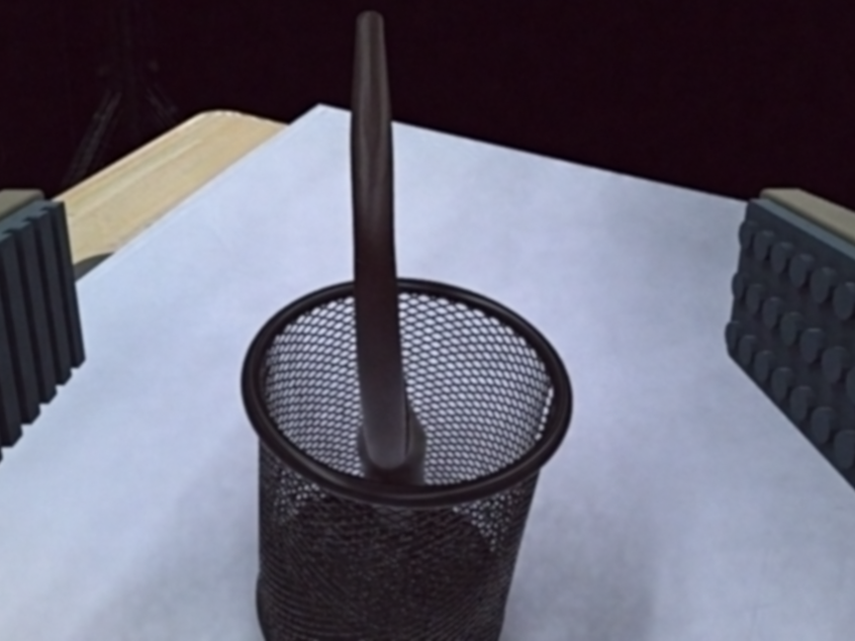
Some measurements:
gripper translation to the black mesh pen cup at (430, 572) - 11 millimeters right; 159 millimeters down; 132 millimeters forward
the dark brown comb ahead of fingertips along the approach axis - 19 millimeters
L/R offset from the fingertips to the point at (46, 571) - 118 millimeters left
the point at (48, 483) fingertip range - 251 millimeters
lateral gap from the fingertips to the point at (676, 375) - 135 millimeters right
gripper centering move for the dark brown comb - 1 millimeter left; 37 millimeters down
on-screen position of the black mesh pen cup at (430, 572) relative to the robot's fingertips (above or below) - below
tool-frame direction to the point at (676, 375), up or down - down
